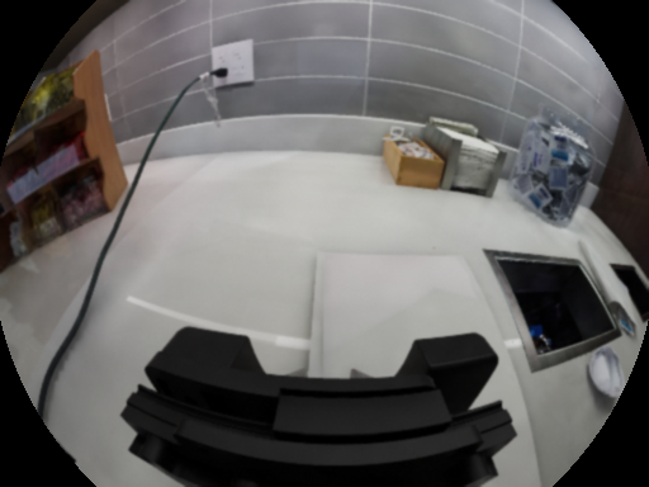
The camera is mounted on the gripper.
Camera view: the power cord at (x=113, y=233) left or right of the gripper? left
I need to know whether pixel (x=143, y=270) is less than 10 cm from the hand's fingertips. no
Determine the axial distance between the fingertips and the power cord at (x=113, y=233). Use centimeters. 9.7 cm
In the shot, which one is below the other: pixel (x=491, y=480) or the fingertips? pixel (x=491, y=480)
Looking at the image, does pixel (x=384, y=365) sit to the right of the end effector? yes
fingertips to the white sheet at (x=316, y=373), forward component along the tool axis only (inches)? 0.4 in
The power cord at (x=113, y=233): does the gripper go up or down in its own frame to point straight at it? up
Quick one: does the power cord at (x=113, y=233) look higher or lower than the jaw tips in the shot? higher
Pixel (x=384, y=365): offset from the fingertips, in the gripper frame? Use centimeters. right: 4.3 cm, down: 1.1 cm, forward: 1.6 cm
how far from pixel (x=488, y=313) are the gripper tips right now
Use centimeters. 17.3 cm
